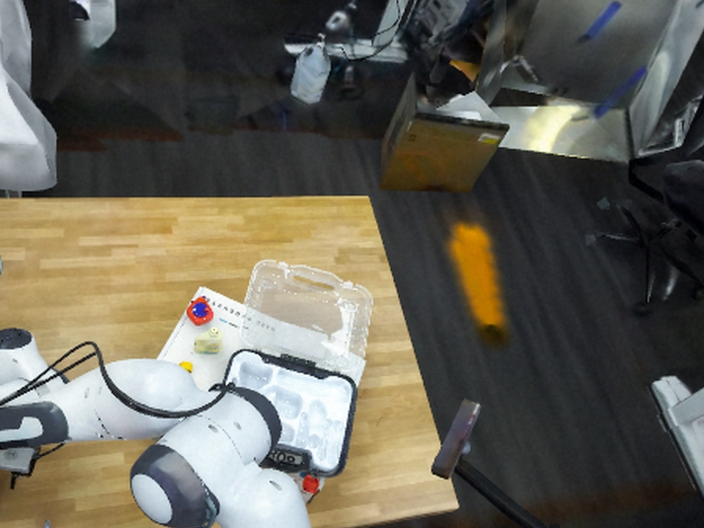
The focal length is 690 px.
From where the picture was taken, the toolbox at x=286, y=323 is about 5.2 feet away.
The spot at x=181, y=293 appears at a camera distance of 5.5 feet.
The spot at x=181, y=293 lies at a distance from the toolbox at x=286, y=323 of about 1.0 feet.
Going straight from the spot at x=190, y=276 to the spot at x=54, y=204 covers 1.3 feet.
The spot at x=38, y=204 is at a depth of 5.6 feet.
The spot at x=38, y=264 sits 5.3 feet from the camera.
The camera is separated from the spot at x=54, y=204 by 5.6 feet.
